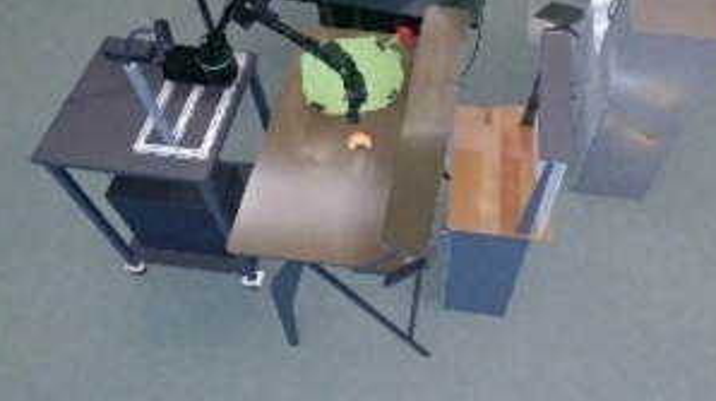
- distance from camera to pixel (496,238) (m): 1.67
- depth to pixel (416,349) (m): 2.02
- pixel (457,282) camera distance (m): 1.95
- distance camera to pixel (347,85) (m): 1.50
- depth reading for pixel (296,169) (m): 1.64
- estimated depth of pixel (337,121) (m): 1.72
